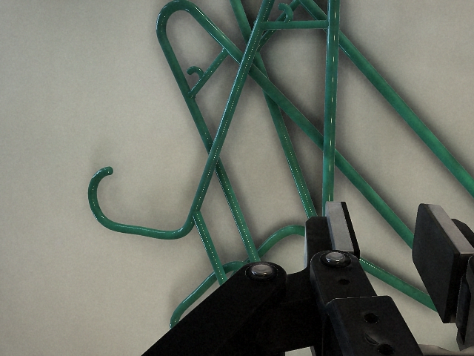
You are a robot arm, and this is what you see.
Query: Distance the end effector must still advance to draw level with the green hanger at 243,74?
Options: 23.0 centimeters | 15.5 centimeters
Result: 23.0 centimeters
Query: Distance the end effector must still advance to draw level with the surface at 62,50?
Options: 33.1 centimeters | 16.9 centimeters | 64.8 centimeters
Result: 33.1 centimeters
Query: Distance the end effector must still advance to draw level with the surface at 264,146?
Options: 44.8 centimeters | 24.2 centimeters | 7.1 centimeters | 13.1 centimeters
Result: 24.2 centimeters
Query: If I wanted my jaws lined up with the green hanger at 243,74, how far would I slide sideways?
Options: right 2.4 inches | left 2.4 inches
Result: left 2.4 inches
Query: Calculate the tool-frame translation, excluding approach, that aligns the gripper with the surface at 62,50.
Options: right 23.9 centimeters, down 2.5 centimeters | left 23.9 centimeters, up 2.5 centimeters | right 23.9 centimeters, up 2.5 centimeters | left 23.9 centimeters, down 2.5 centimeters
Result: left 23.9 centimeters, up 2.5 centimeters
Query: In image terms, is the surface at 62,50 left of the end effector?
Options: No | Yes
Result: Yes
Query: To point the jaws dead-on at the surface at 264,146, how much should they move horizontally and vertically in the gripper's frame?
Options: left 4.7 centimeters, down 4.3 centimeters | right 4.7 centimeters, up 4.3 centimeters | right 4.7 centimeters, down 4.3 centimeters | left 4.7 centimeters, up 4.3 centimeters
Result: left 4.7 centimeters, down 4.3 centimeters
